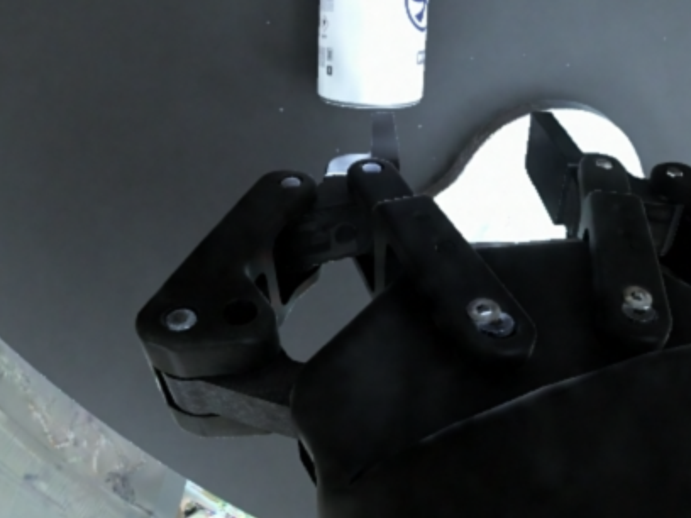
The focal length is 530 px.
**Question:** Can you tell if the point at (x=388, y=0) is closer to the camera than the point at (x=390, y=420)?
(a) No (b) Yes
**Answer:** (a)

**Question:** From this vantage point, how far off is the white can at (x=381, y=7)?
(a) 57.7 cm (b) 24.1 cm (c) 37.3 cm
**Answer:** (b)

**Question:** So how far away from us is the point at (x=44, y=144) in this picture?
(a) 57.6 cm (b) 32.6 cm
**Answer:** (b)

